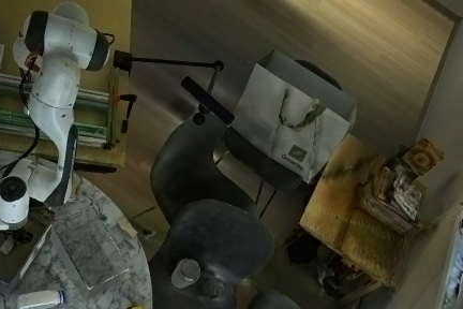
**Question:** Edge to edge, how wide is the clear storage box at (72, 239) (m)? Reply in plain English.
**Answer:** The clear storage box at (72, 239) is approximately 0.18 meters in width.

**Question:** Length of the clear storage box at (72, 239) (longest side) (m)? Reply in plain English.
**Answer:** The longest measurement of the clear storage box at (72, 239) is around 0.27 meters.

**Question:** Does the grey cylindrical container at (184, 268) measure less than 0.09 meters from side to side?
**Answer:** nope

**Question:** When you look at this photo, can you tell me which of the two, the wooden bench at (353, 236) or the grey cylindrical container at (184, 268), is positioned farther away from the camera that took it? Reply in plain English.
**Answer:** Of the wooden bench at (353, 236) and the grey cylindrical container at (184, 268), the one with the larger depth is the wooden bench.

